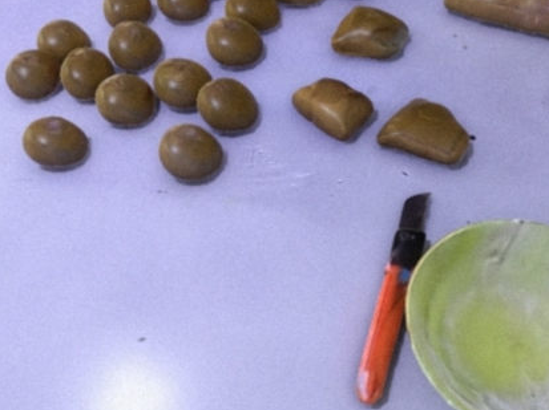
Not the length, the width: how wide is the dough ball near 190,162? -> approximately 2.4 inches
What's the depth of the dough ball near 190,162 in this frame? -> approximately 17.6 inches
